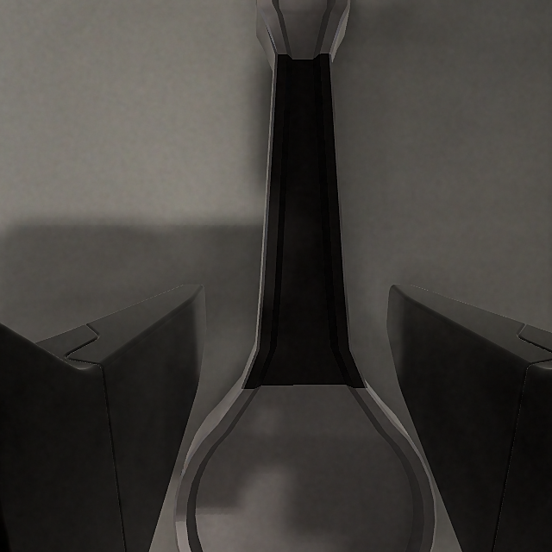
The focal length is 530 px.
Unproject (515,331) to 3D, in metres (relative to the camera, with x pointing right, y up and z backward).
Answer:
(0.033, -0.008, -0.074)

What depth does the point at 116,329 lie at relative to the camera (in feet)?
0.25

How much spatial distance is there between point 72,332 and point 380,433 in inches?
2.70

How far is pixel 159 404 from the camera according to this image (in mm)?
80

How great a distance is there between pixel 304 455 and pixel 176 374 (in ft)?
0.13

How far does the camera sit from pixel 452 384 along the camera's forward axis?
0.260 feet

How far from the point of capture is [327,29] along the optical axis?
0.11 meters

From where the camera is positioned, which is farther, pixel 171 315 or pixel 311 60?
pixel 311 60

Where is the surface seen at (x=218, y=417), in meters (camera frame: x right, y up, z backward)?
(-0.012, -0.029, -0.112)

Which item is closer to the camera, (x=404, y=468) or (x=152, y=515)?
(x=152, y=515)

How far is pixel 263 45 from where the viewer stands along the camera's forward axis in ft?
0.39

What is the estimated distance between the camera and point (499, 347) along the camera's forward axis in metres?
0.07

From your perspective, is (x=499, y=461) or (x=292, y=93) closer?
(x=499, y=461)

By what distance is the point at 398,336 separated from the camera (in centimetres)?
10.2

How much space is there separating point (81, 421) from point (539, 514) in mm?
51

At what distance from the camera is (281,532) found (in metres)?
0.11

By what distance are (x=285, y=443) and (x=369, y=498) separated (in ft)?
0.07
